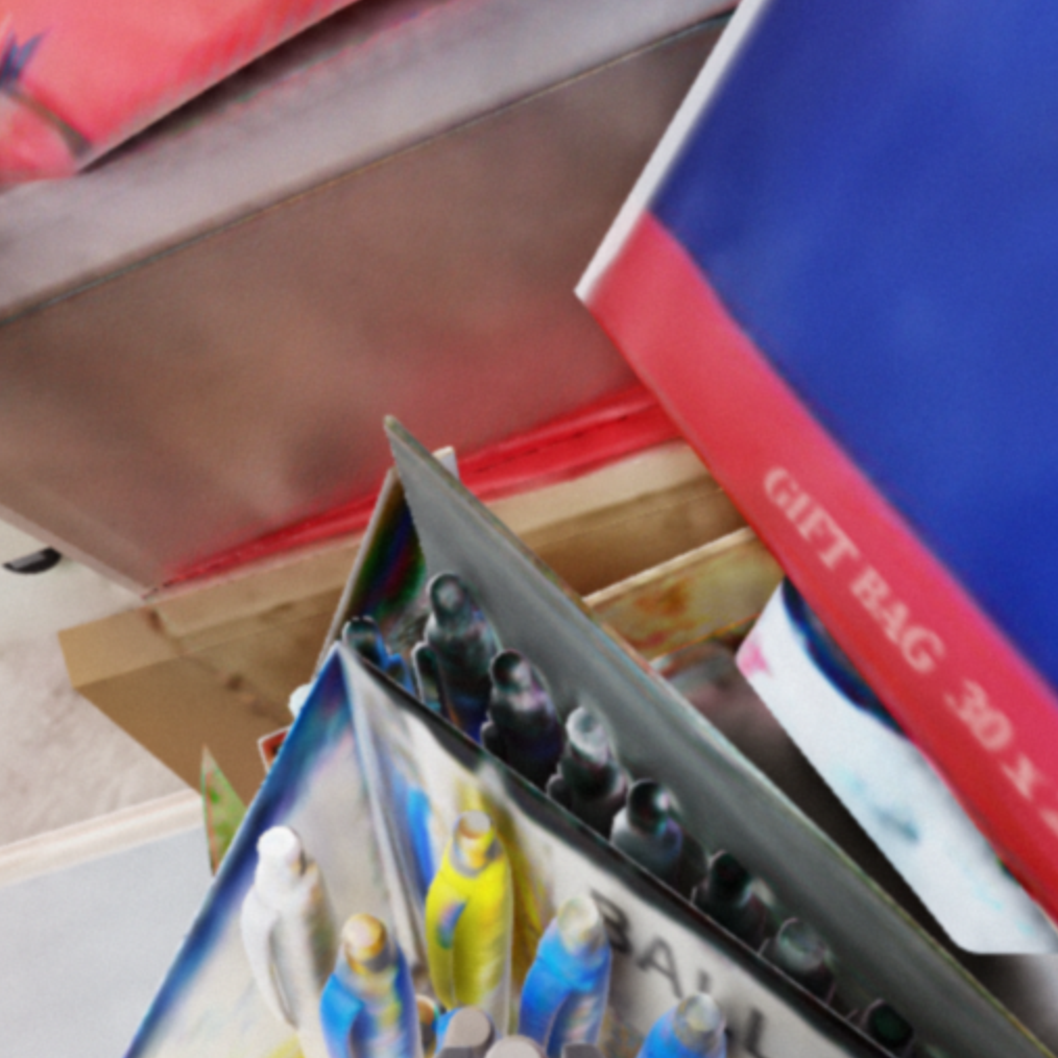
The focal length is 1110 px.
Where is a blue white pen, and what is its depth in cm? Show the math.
Location: (376, 1002)
Edge pixels: (325, 1047), (419, 1028)
Size in pixels = sqrt((419 - 325)**2 + (1047 - 1028)**2) = 96 px
Physical size ~ 1.2 cm
Distance from the camera = focal length * physical size / size in pixels = 1110 * 1.2 / 96 = 13.9 cm
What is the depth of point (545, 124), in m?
0.305
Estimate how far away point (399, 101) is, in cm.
28.4
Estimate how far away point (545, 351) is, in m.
0.396
